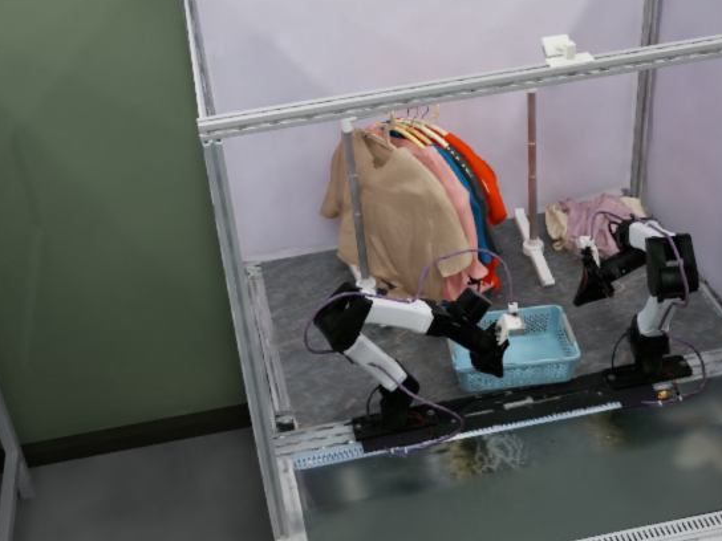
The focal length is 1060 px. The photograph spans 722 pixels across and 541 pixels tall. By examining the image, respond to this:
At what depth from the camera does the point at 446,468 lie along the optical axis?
2.386 meters

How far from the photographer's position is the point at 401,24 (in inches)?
111.14

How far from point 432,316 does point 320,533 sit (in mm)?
523

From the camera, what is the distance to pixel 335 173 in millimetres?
2950

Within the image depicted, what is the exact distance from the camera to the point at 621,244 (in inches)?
99.45

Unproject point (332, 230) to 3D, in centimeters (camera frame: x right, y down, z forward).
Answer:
(-8.5, -12.0, 314.6)

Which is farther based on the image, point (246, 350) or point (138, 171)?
point (138, 171)

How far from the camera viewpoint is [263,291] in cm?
301.7

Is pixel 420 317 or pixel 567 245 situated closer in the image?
pixel 420 317

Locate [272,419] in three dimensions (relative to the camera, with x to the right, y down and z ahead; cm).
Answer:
(-21.7, 36.7, 261.9)

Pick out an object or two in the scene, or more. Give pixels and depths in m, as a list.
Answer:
- clothes rack (523, 224): 3.117 m
- beige cloth (554, 212): 3.095 m

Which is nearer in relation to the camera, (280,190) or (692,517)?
(692,517)

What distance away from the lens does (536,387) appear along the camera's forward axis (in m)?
2.579

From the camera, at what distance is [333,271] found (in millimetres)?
3043

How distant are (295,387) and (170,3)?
1.076 metres

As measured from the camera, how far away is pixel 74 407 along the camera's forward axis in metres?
3.527

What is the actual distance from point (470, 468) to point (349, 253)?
825 mm

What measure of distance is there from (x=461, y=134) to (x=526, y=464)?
106.6 centimetres
